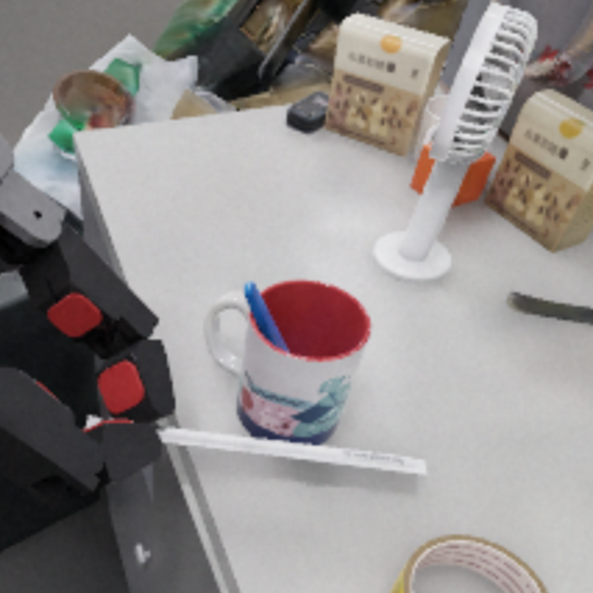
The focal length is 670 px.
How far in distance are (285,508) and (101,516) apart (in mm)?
1002

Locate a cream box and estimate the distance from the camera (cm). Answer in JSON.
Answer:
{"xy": [374, 82], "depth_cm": 80.8}

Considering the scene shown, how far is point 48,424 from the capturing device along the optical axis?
33.1cm

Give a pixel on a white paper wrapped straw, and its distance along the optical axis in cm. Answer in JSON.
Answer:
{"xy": [363, 455], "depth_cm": 43.4}

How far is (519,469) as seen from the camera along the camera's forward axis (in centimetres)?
51.2

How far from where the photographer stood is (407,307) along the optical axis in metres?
0.637

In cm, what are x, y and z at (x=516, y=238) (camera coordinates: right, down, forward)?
(20.8, -4.7, 74.5)

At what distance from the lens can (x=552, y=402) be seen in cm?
57.1

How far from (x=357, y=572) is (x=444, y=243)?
0.385 meters

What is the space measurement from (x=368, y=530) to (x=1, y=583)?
102.1cm

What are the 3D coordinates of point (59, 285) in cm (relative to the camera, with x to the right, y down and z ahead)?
(-14.8, -0.6, 40.4)

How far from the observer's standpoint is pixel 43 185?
1.144 m

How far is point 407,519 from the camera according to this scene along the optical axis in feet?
1.510

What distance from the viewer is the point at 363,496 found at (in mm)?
468

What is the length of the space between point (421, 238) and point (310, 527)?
31.2 cm

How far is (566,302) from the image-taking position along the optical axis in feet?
2.214
